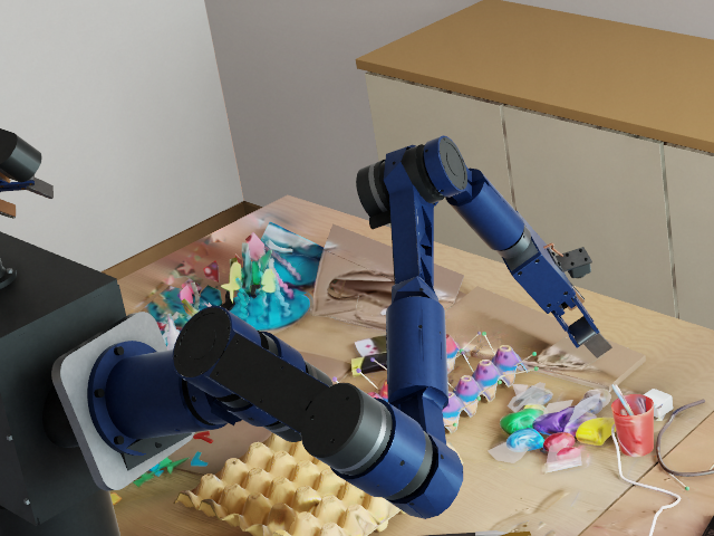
Measured point to point, the teal craft disc at [288, 308] and the small pink packet at [565, 460] are 2 feet apart.
Between the small pink packet at [565, 460] and the surface at [423, 487], the one that lies farther from the camera is the small pink packet at [565, 460].
The blue pouch at [523, 442] sits 9 feet from the camera.
The range from the camera to the teal craft disc at [288, 308] is 11 feet.
In this photo, of the surface at [180, 352] and the surface at [579, 75], the one closer to the camera is the surface at [180, 352].
The scene depth at the surface at [192, 380] is 7 feet.
The camera is separated from the surface at [653, 103] by 12 feet.
The 3D distance between the blue pouch at [523, 442] and the surface at [314, 475] comes to 1 foot.
